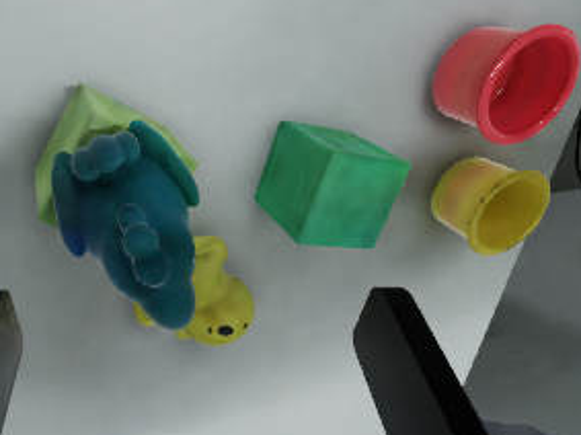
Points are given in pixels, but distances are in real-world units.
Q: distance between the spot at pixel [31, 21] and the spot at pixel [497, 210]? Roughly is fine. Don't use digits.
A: Thirty-four centimetres
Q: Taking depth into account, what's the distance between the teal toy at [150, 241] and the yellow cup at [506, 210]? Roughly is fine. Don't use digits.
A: Thirty-two centimetres
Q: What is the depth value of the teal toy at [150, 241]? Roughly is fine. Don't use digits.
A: Thirteen centimetres
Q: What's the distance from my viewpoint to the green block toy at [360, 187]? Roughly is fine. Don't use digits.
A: Twenty-six centimetres
